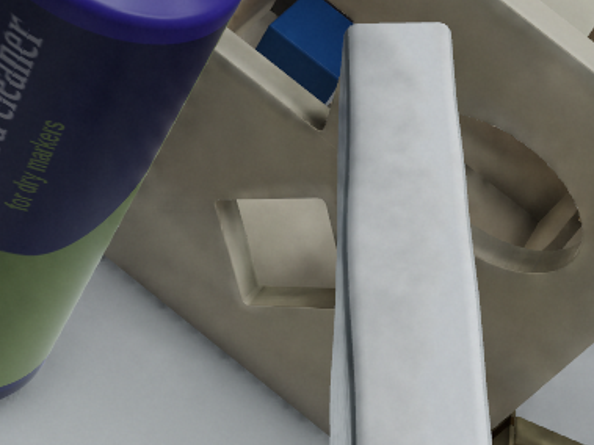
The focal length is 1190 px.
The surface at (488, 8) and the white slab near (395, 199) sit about 0.133 meters from each other.
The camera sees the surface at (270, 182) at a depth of 0.290 meters.
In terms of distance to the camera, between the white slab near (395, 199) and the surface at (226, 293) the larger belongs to the surface at (226, 293).
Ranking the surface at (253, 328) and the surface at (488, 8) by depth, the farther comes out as the surface at (253, 328).
